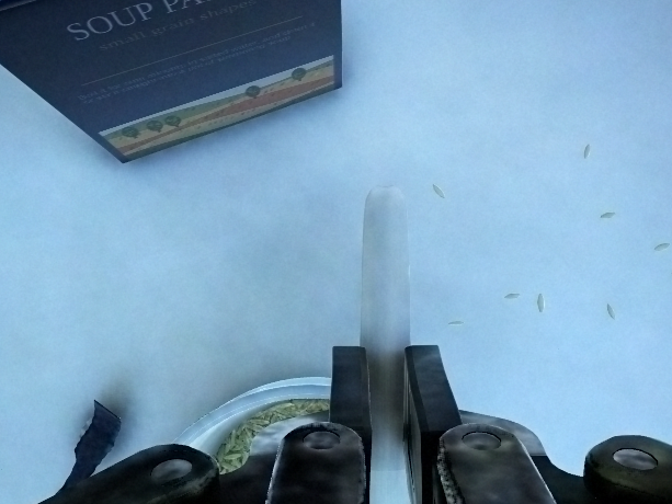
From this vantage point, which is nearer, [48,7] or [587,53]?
[48,7]

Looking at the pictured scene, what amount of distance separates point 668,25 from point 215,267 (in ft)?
0.780

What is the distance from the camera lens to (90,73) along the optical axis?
0.226 metres

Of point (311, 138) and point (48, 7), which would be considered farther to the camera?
point (311, 138)

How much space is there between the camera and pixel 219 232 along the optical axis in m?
0.302

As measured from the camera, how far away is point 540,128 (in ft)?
1.001

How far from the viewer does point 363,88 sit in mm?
309

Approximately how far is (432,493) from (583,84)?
0.843 ft

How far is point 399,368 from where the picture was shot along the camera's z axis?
0.132 metres

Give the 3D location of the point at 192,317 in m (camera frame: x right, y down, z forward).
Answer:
(-0.064, 0.029, 0.298)

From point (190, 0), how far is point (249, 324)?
14.3 centimetres

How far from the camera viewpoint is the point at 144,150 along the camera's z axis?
301mm

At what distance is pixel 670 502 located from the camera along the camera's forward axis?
0.248ft

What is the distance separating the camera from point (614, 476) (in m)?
0.080

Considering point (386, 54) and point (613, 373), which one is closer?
point (613, 373)

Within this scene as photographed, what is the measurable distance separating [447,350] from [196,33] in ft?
0.545

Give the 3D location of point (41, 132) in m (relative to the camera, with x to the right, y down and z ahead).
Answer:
(-0.135, -0.055, 0.310)
